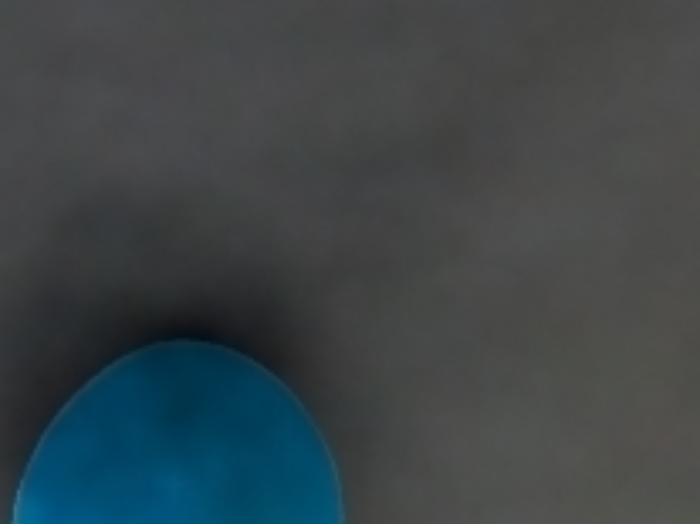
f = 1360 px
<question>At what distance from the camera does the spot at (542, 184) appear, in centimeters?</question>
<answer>about 14.4 cm</answer>
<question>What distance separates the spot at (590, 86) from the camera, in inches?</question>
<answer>about 5.5 in</answer>
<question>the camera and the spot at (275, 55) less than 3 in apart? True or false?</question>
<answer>false</answer>
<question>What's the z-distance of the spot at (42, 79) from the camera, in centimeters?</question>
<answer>about 13.3 cm</answer>
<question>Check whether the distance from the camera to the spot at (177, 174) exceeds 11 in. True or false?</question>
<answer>false</answer>
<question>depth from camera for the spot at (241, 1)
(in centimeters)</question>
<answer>about 13.3 cm</answer>
